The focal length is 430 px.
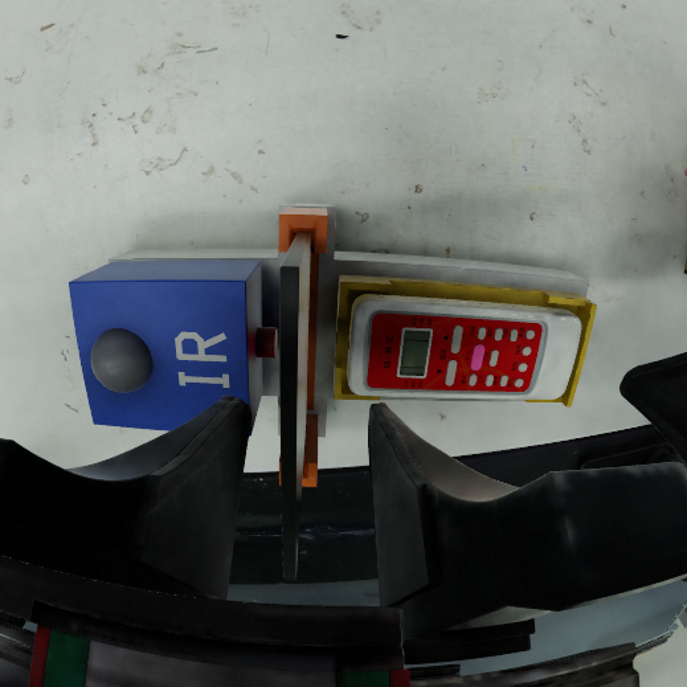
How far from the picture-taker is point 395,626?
27mm

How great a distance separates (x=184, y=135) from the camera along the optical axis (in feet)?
0.74

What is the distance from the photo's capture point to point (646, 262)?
10.42 inches

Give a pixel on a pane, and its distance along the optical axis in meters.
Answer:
(295, 320), 0.112 meters

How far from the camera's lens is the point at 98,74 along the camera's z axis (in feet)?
0.67

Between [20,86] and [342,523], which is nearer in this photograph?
[20,86]

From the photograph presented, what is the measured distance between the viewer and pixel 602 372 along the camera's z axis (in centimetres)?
29.6

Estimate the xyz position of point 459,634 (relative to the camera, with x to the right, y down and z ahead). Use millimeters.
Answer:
(22, 54, 65)

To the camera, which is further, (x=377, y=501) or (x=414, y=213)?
(x=414, y=213)

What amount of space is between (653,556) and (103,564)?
6.9cm

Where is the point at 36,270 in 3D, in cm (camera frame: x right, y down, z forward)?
(-21.5, -5.3, 24.7)

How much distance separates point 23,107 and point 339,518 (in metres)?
0.39

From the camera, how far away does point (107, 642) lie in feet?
0.08

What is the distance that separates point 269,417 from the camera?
29.5 centimetres

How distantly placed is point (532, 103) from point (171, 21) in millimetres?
228

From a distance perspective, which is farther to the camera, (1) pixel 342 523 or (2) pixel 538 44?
(1) pixel 342 523

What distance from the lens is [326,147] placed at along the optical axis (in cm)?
23.3

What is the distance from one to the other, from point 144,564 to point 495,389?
8.26 inches
